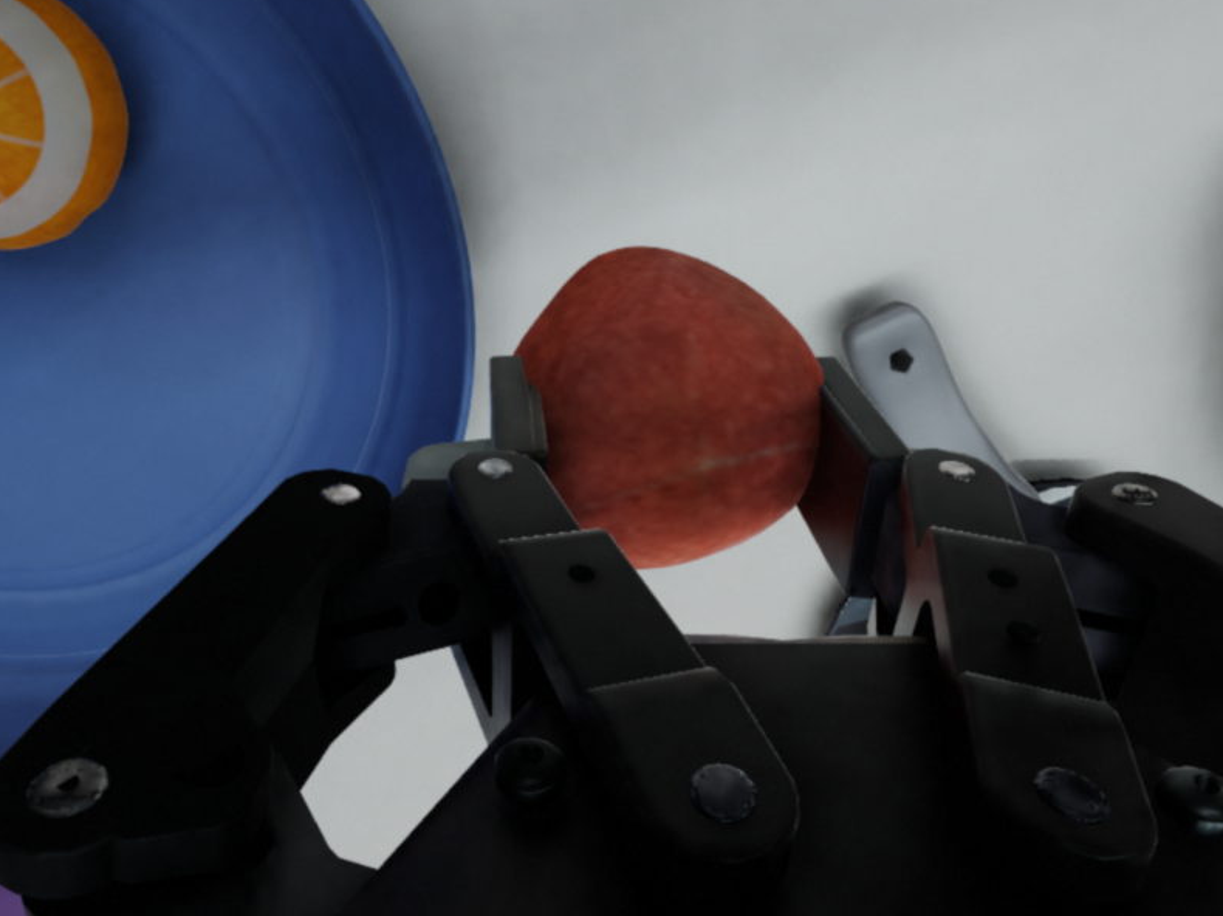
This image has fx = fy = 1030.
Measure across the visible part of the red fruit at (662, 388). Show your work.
True size ~ 5.0 cm
Opposite edges: (581, 267), (759, 533)
Size in pixels = sqrt((759 - 581)**2 + (533 - 267)**2) = 320 px
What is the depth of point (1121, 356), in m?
0.287
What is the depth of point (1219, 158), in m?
0.266
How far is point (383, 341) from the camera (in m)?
0.265
